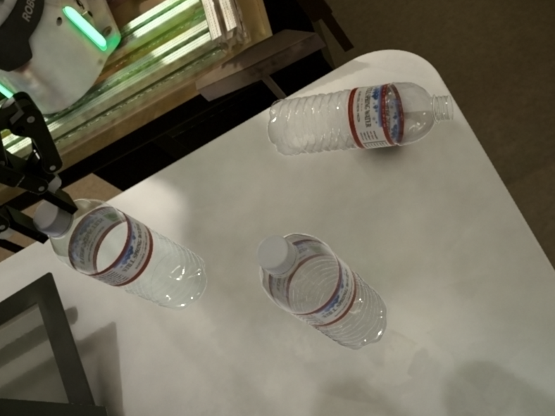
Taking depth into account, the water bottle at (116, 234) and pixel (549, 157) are 1.11 metres apart.
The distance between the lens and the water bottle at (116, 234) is 0.57 metres.
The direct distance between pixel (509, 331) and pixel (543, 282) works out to 0.05 metres.
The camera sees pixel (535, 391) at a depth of 0.57 metres.
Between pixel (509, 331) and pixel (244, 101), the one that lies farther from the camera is pixel (244, 101).
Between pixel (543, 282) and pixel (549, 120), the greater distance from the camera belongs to pixel (549, 120).
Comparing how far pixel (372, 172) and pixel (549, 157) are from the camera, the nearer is pixel (372, 172).
